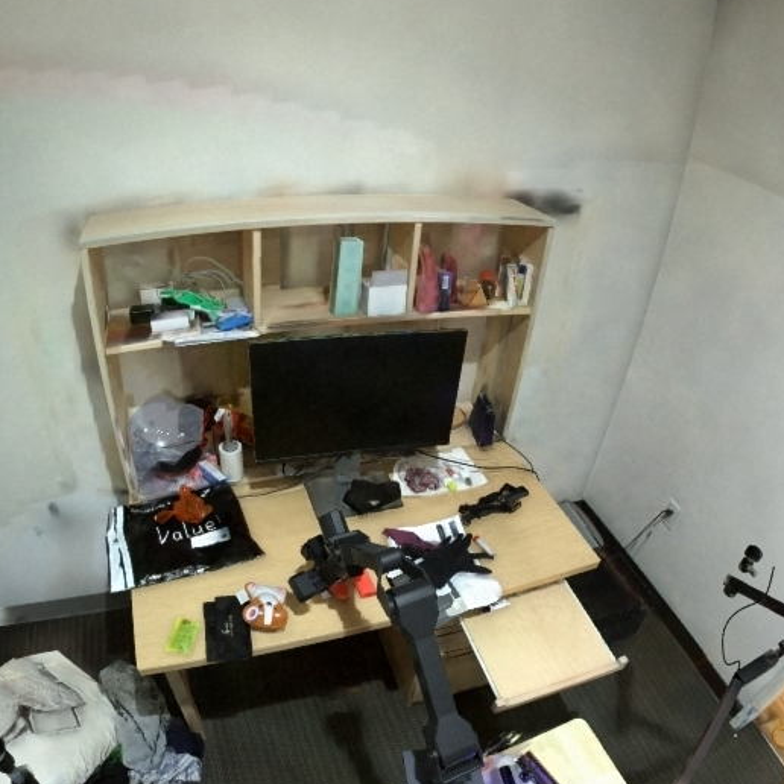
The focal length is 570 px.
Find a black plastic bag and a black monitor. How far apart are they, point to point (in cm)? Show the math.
Black plastic bag: at (135, 553), depth ≈ 136.5 cm
Black monitor: at (392, 373), depth ≈ 139.0 cm
Difference across the image ≈ 79.5 cm
Depth difference = 139.0 − 136.5 = 2.5 cm
Distance = √(difference across the image² + depth difference²) = √(79.5² + 2.5²) = 79.5 cm
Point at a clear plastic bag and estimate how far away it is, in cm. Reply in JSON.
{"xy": [148, 438], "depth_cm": 149.7}
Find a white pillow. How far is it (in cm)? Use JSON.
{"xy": [58, 780], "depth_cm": 123.9}
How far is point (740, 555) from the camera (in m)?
1.790
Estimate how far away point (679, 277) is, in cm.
186.9
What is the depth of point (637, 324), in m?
2.104
